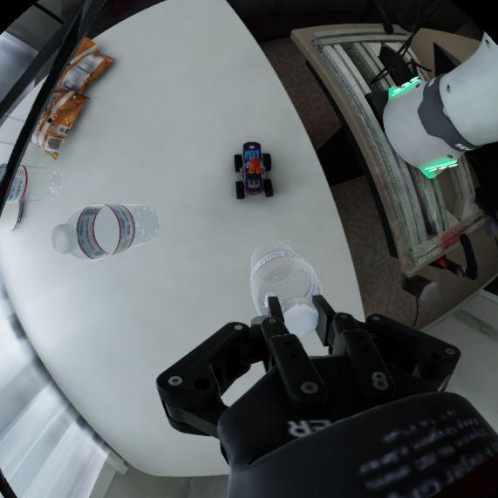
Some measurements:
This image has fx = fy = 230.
Input: Is the water bottle at column 267, row 278 left or right of the gripper, and by how much? In centimeters, please. Roughly is fine. Don't use digits.
Output: Two centimetres left
Input: How far must the end effector move forward until its tips are level with the purple toy car at column 256, row 186? In centimeters, please. Roughly is fine. Don't use digits.
Output: Sixteen centimetres
Input: How much do I need to move up or down, in my own frame, to center the gripper on the purple toy car at column 256, row 186? In centimeters, please. Roughly is fine. Don't use digits.
Output: Ten centimetres up
